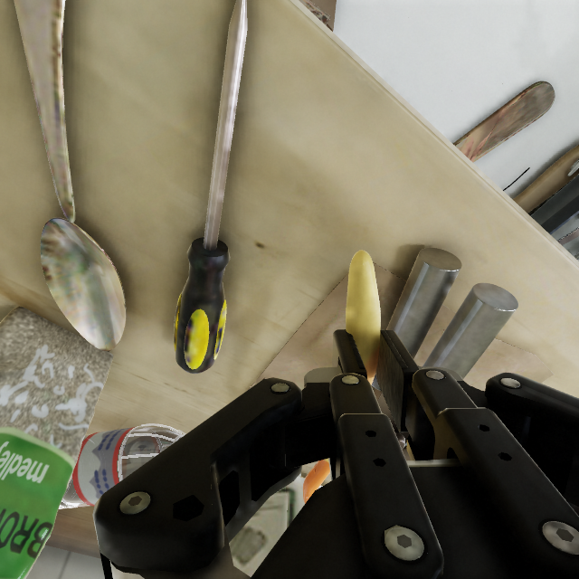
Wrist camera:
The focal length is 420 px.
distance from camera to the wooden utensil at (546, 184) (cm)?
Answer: I'd estimate 38.4 centimetres.
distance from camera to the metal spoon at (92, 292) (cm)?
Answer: I'd estimate 24.2 centimetres.
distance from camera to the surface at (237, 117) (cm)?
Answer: I'd estimate 17.7 centimetres.
